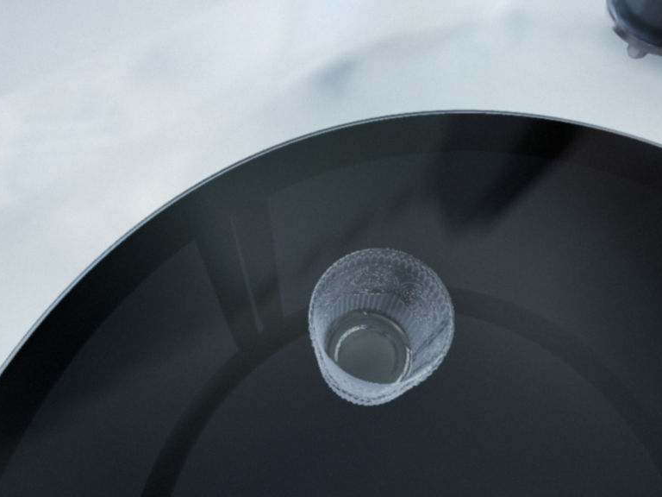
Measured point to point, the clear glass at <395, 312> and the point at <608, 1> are 1055 mm apart.
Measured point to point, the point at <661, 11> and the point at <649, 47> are 69 mm apart.
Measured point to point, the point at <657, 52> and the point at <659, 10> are 81 mm apart.
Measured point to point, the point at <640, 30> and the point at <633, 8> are 46 mm apart.
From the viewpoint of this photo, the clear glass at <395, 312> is 357 mm away.
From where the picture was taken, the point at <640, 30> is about 1036 mm away.
